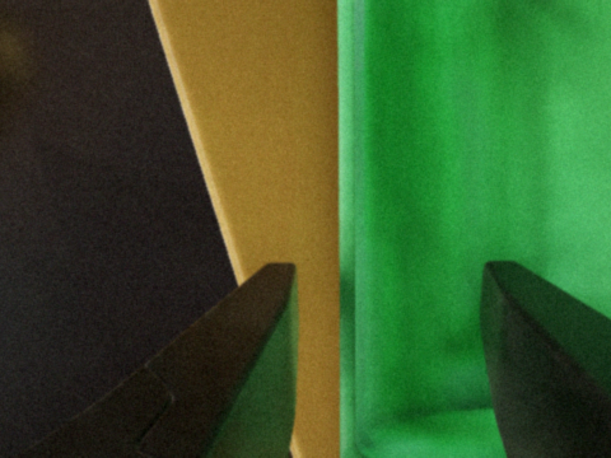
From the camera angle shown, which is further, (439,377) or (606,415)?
(439,377)

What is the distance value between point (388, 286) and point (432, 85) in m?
0.034

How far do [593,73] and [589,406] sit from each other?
7.4 cm

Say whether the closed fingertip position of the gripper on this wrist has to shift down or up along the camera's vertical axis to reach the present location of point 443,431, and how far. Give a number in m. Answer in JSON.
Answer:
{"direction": "down", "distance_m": 0.022}

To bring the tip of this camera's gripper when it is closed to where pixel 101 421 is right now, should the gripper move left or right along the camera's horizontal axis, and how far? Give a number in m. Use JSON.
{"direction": "left", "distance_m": 0.029}

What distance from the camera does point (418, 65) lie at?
0.127 meters

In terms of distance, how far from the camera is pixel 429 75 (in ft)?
0.420

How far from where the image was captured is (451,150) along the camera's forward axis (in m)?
0.130

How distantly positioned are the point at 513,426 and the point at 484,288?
0.81 inches

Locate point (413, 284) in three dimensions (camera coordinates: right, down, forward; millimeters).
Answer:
(18, 9, 129)

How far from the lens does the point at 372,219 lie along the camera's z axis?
0.120 metres

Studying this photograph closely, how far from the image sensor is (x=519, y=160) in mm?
131

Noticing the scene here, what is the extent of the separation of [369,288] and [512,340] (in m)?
0.032

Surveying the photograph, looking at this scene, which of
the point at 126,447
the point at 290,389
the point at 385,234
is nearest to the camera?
the point at 126,447

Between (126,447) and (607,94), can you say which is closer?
(126,447)

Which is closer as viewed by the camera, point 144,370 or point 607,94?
point 144,370

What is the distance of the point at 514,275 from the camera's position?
0.099 m

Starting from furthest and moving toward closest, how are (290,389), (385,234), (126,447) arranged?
1. (385,234)
2. (290,389)
3. (126,447)

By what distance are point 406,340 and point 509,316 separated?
0.039 metres

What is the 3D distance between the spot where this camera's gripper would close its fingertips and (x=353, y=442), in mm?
22

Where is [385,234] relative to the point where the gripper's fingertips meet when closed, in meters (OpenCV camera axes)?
(0.001, -0.009, 0.013)

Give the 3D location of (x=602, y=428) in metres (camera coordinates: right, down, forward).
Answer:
(0.026, 0.018, 0.069)

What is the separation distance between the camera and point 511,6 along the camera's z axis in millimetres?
129

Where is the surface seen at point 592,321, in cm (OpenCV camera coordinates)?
(3.1, 1.0, 8.4)

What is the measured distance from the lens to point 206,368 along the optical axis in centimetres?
7.6

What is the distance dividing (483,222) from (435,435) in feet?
0.119

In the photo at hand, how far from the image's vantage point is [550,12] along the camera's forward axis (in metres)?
0.129
